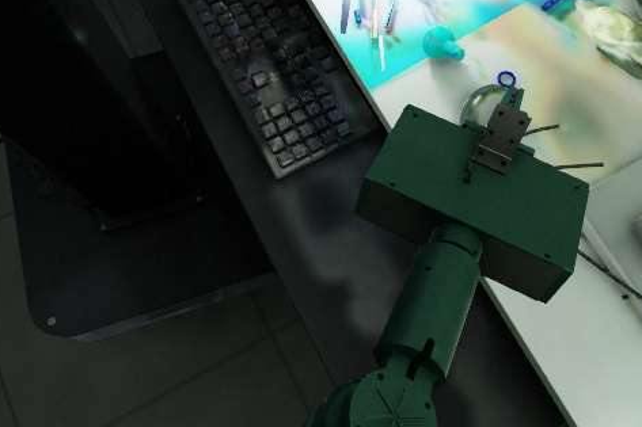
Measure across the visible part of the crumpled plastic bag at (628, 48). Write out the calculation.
True size ≈ 5.6 cm
Edge pixels: (619, 67), (641, 22)
Apparent size = √((641 - 619)² + (67 - 22)²) = 50 px
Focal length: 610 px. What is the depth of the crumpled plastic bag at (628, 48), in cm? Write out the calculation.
Depth = focal length × true size / apparent size = 610 × 5.6 / 50 = 68.3 cm
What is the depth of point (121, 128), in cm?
74.7
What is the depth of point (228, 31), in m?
0.874
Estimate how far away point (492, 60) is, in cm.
70.2
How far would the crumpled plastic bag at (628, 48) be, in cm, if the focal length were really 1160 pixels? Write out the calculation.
Depth = focal length × true size / apparent size = 1160 × 5.6 / 50 = 129.9 cm
